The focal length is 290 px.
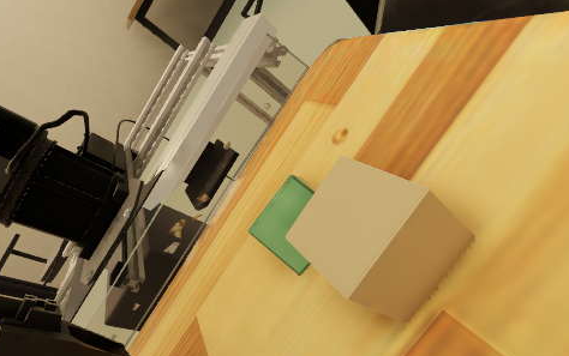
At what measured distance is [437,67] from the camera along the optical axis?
120 mm

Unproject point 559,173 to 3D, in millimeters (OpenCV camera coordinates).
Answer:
(63, 0, 77)

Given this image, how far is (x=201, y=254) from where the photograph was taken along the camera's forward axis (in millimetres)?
180

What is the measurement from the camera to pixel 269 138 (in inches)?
7.34

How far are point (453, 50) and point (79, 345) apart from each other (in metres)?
0.166

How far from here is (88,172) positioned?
0.914 feet

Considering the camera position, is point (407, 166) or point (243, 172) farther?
point (243, 172)

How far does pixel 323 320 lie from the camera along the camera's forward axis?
0.098 metres

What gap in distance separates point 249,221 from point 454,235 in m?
0.104

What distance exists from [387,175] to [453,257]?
2.9 centimetres

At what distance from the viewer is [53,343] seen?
0.082m

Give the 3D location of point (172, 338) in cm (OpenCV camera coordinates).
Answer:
(-6.7, 9.5, 15.8)

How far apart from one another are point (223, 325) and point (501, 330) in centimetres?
10.7

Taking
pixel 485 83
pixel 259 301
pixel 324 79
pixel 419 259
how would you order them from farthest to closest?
pixel 324 79, pixel 259 301, pixel 485 83, pixel 419 259

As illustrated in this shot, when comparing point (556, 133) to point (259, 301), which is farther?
point (259, 301)

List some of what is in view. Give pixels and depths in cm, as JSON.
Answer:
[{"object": "wooden block", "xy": [377, 229], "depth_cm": 6.8}]

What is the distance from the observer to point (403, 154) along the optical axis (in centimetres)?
11.0

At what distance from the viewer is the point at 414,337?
3.07 inches
